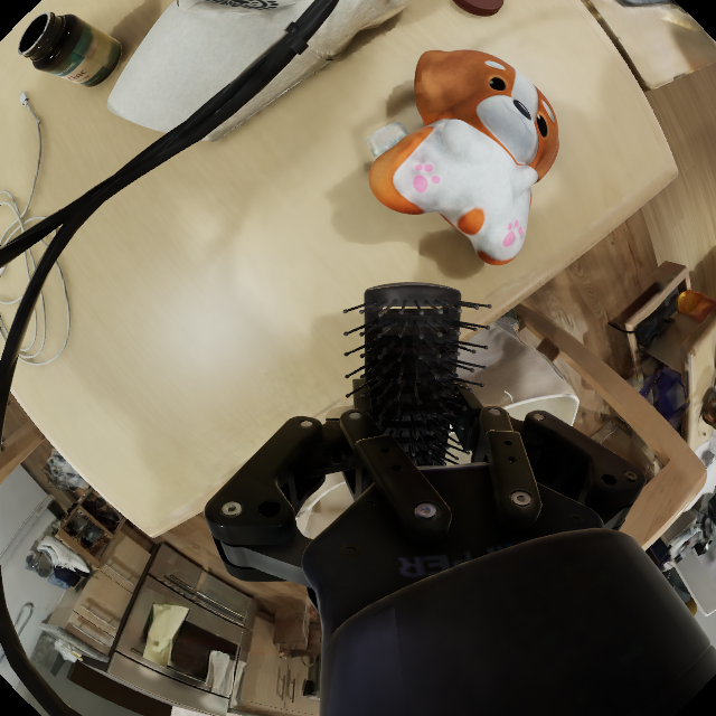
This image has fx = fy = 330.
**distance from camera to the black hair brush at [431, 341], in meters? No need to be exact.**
Maybe 0.14m.

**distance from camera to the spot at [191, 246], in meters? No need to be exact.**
Maybe 0.21m.

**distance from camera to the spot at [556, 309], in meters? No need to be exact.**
Maybe 1.01m.

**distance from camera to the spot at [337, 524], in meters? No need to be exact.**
Maybe 0.07m.

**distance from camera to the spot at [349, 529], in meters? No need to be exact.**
Maybe 0.07m.

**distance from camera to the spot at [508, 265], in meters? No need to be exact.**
Maybe 0.21m.

